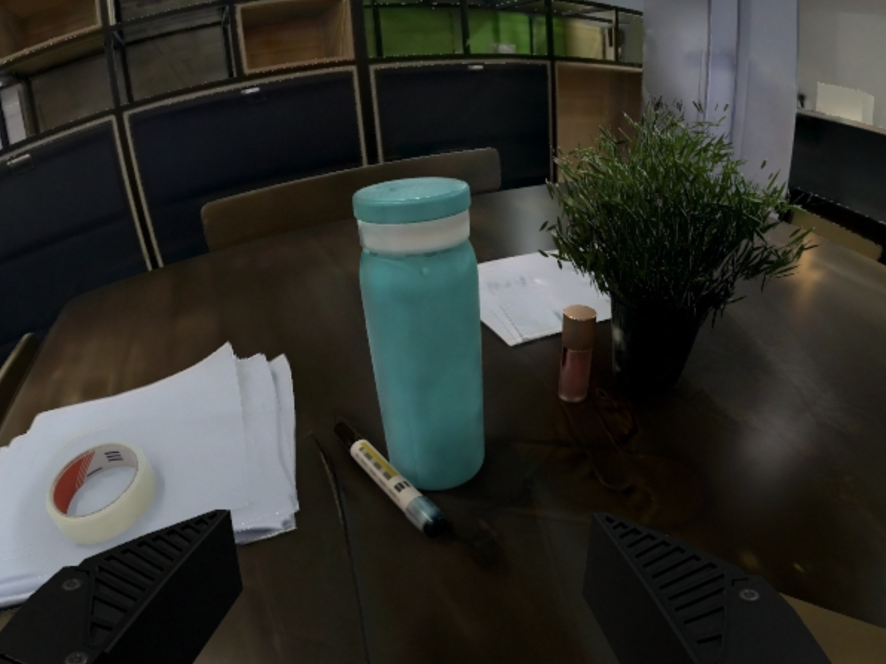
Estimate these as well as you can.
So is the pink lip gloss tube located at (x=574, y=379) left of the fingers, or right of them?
right
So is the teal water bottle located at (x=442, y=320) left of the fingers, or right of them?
right
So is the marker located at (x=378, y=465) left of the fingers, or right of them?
left
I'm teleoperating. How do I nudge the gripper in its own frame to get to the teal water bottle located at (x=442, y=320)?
12 mm right / 59 mm up / 122 mm forward
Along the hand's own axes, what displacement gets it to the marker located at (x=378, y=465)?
31 mm left / 43 mm down / 180 mm forward
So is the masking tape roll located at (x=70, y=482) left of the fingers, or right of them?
left
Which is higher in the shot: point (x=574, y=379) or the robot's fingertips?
point (x=574, y=379)
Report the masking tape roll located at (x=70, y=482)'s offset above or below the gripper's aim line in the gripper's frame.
68 mm down
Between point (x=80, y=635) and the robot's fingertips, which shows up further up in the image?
the robot's fingertips
